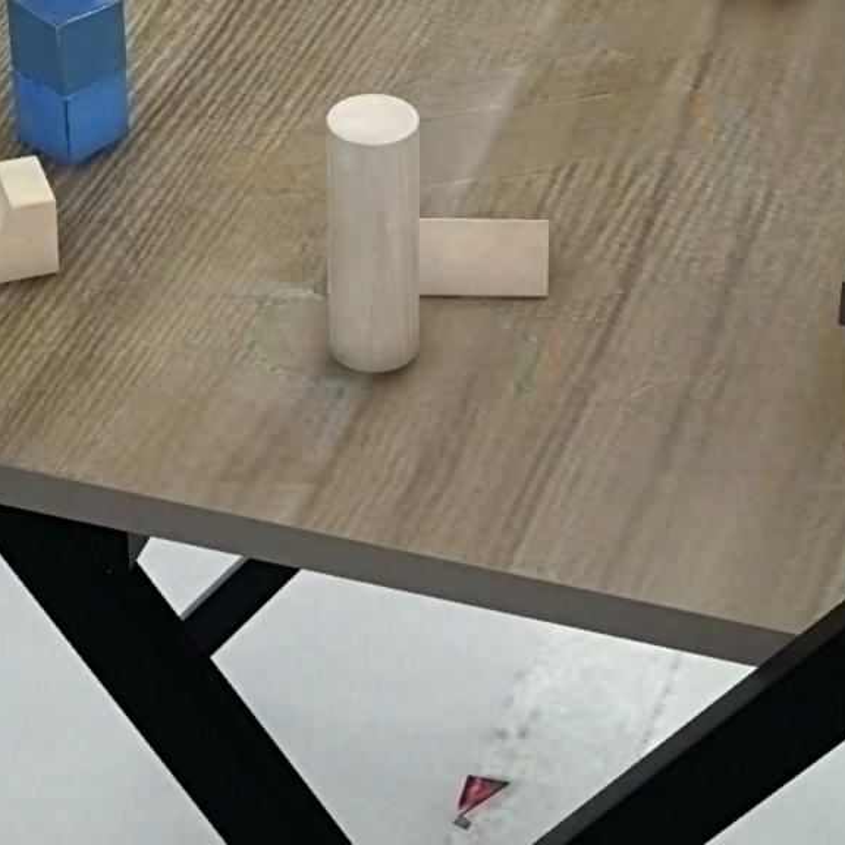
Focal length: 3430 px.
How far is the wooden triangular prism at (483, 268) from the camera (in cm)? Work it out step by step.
Real size ≈ 2.6 cm
Opposite edges: (483, 220), (483, 295)
Apparent size = 295 - 220 = 75 px
Distance from the camera = focal length × real size / apparent size = 3430 × 2.6 / 75 = 118.9 cm
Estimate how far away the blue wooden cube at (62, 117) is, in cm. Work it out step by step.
Real size ≈ 4.1 cm
Opposite edges: (14, 117), (128, 117)
Apparent size = 128 - 14 = 114 px
Distance from the camera = focal length × real size / apparent size = 3430 × 4.1 / 114 = 123.4 cm
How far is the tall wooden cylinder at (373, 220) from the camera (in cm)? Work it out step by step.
Real size ≈ 9.4 cm
Opposite edges: (373, 93), (373, 372)
Apparent size = 372 - 93 = 279 px
Distance from the camera = focal length × real size / apparent size = 3430 × 9.4 / 279 = 115.6 cm
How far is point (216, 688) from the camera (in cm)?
113.4
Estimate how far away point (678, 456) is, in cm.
109.2
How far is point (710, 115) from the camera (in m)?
1.250
